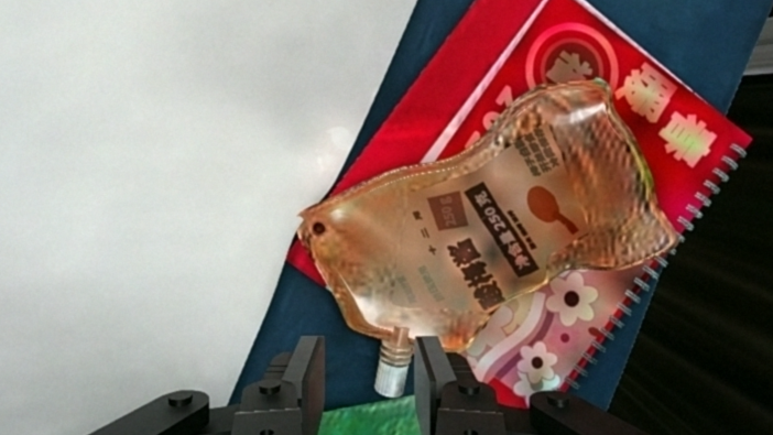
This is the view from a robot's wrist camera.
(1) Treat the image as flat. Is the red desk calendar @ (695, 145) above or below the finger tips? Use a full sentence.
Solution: In the image, the red desk calendar @ (695, 145) is above the finger tips.
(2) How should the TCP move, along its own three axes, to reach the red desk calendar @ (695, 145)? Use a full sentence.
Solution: The hand-frame displacement from the fingertips to the red desk calendar @ (695, 145) is 18.1 cm right, 6.9 cm up and 14.9 cm forward.
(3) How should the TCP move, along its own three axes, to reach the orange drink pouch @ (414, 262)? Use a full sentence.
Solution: The hand-frame displacement from the fingertips to the orange drink pouch @ (414, 262) is 2.3 cm right, 0.8 cm up and 13.1 cm forward.
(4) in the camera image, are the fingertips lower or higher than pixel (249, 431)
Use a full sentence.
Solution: In the camera image, the fingertips appear higher than pixel (249, 431).
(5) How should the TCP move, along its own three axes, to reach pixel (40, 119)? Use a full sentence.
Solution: The hand-frame displacement from the fingertips to pixel (40, 119) is 16.7 cm left, 8.2 cm up and 12.0 cm forward.
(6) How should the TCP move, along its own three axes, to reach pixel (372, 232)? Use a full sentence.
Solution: The hand-frame displacement from the fingertips to pixel (372, 232) is 0.1 cm right, 2.4 cm up and 13.0 cm forward.
